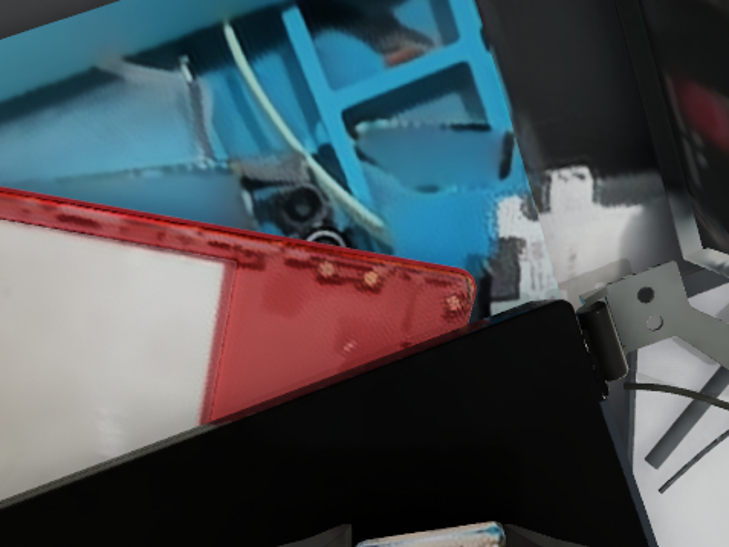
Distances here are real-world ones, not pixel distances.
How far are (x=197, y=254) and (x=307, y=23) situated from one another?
74mm

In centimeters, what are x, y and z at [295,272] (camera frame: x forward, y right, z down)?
(18.8, -2.0, 0.0)

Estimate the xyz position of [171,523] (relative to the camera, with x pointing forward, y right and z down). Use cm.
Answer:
(18.6, -5.7, 7.5)

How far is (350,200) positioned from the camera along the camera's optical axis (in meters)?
0.19

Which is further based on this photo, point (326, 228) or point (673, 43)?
point (326, 228)

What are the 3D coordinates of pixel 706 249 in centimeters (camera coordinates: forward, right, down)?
(17.8, 10.4, -0.7)

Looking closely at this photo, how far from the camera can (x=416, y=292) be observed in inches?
7.39

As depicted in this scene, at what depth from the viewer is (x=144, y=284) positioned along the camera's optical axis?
18.9 centimetres

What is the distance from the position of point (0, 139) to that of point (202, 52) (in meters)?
0.07

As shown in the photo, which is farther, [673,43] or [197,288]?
[197,288]

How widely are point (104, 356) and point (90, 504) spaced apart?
0.144 ft

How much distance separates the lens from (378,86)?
0.18m

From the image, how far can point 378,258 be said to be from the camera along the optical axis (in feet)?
0.61

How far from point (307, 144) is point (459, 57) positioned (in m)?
0.05

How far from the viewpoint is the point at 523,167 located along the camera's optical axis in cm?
18.4

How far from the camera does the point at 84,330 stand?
192 millimetres

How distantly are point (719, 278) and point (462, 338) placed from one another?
0.08 meters

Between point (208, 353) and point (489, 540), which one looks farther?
point (208, 353)

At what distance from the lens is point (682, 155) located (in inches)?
6.76

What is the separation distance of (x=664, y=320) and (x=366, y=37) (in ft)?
0.39

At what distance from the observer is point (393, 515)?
180 millimetres
